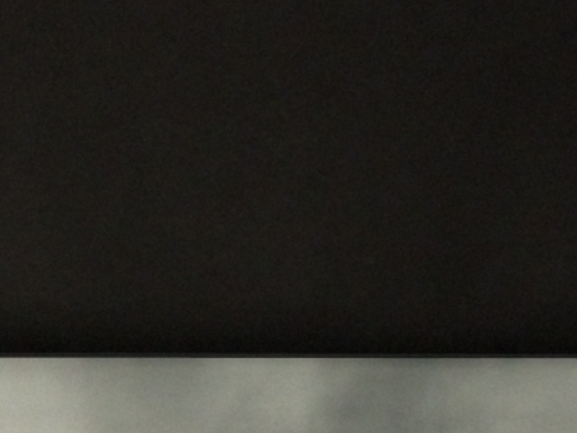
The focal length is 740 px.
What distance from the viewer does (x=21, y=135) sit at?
0.329ft

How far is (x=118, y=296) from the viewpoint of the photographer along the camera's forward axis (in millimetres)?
99

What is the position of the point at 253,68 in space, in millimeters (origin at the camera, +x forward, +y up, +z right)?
(103, 20, -5)

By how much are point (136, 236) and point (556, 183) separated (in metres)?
0.058

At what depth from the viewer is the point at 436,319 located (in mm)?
102

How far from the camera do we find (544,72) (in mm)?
105

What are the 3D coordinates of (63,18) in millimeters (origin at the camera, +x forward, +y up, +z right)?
(102, 26, -30)

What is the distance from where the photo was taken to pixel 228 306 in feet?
0.328

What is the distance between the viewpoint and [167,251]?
10.0 cm

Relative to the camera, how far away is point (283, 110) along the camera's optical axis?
0.337ft

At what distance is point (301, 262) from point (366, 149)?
0.058 feet

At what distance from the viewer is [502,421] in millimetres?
94

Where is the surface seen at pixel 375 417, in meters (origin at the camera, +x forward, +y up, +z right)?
(0.093, -0.026, 0.011)

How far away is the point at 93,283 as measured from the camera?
0.099m
